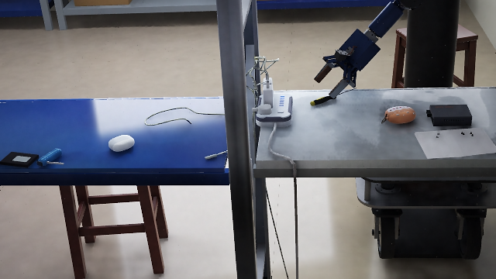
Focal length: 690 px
Exceeds 7 centimetres in width: the dark grey metal cover at pixel (450,111)?
Yep.
In this picture, how far from the camera is the white paper at pixel (461,143) in cm? Round it. Say it as you would aloud.
One hundred sixty-six centimetres.
Tell me the distance from the camera to the orange earphone case at pixel (396,117). Give it in cm. Round it. Say it as you would aloud.
One hundred seventy-five centimetres.
If you measured from the camera, would the white power strip at pixel (279,115) or the wooden stool at pixel (153,193) be closer?
The white power strip.
Looking at this photo, what's the depth of the dark grey metal cover at pixel (450,111) in cm? Round it. Say it as you would aloud.
One hundred seventy-six centimetres.
